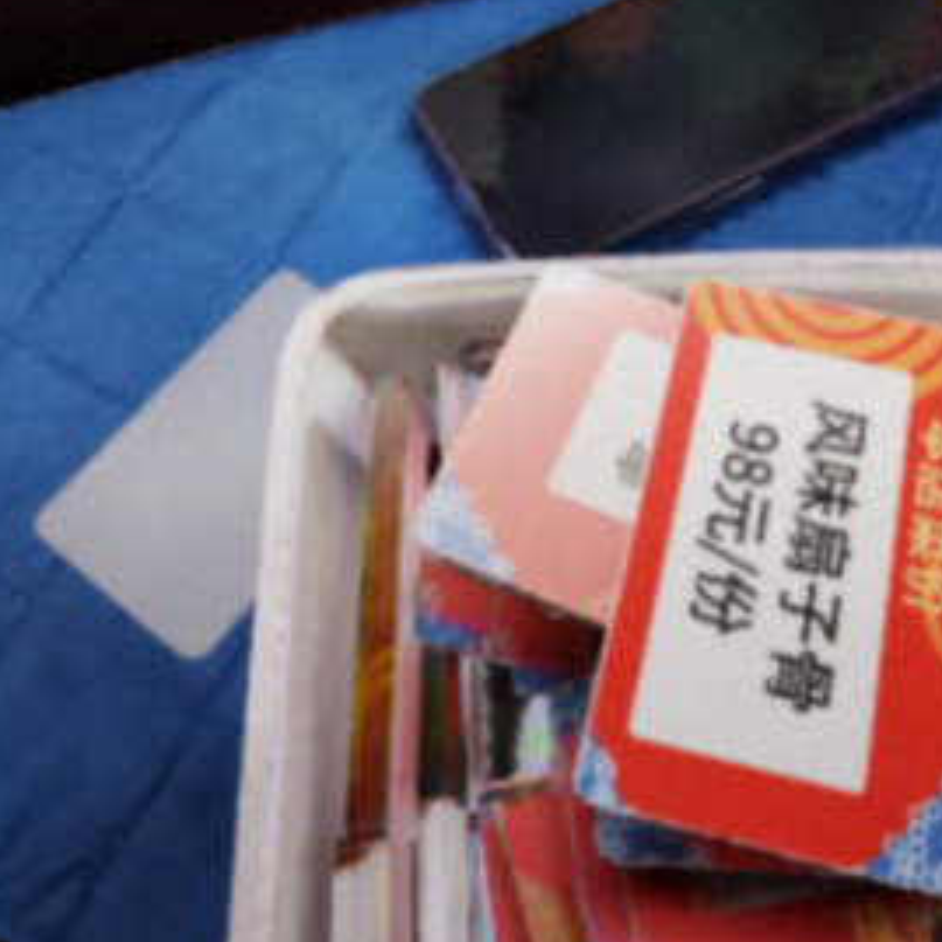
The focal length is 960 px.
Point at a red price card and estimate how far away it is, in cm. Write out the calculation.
Pixel: (824, 569)
Opposite edges: (762, 850), (882, 311)
Apparent span = sqrt((882 - 762)^2 + (850 - 311)^2) = 552 px
True span: about 8.9 cm
Distance = focal length * true span / apparent span = 960 * 8.9 / 552 = 15.5 cm
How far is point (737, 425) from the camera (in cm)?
15.7
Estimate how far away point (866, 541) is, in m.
0.15
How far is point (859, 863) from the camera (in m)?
0.13
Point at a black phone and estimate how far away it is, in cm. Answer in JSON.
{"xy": [639, 169], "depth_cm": 27.5}
